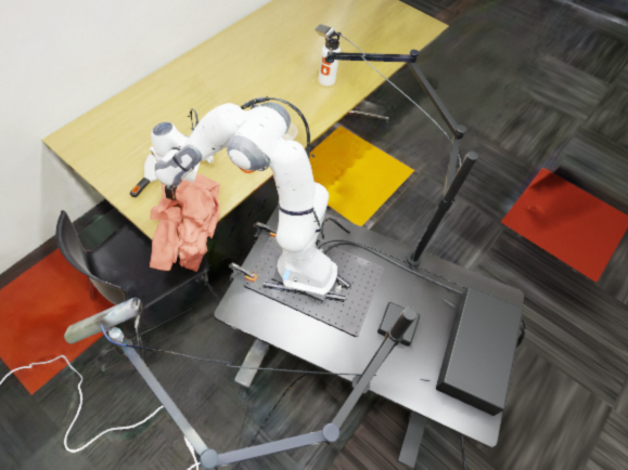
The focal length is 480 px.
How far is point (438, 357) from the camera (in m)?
1.671
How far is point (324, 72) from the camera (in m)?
2.442
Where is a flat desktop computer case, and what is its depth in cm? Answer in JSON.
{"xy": [490, 339], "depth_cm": 162.8}
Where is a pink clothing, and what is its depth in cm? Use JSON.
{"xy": [165, 242], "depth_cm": 190.3}
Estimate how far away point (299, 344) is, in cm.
167.1
